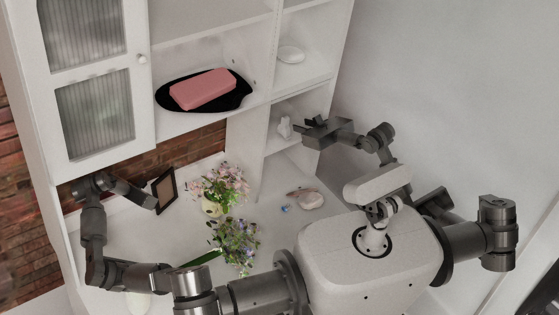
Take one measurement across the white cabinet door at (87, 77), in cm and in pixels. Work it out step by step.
True span ≈ 29.7 cm
Endpoints: (27, 93), (151, 61)
Apparent span = √((151 − 27)² + (93 − 61)²) = 128 px
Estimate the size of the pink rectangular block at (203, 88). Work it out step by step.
True span ≈ 21.2 cm
Endpoints: (174, 100), (234, 77)
Apparent span = √((234 − 174)² + (100 − 77)²) = 64 px
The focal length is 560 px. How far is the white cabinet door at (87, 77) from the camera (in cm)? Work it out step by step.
Distance = focal length × true span / apparent span = 560 × 29.7 / 128 = 129.9 cm
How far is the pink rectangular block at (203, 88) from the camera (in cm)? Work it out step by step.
Distance = focal length × true span / apparent span = 560 × 21.2 / 64 = 185.5 cm
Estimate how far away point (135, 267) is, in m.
1.354
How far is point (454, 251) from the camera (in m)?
1.351
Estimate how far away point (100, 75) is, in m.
1.330
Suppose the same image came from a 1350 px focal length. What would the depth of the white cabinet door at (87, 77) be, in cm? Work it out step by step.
Distance = focal length × true span / apparent span = 1350 × 29.7 / 128 = 313.2 cm
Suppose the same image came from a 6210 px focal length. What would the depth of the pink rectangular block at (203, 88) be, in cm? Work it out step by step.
Distance = focal length × true span / apparent span = 6210 × 21.2 / 64 = 2057.1 cm
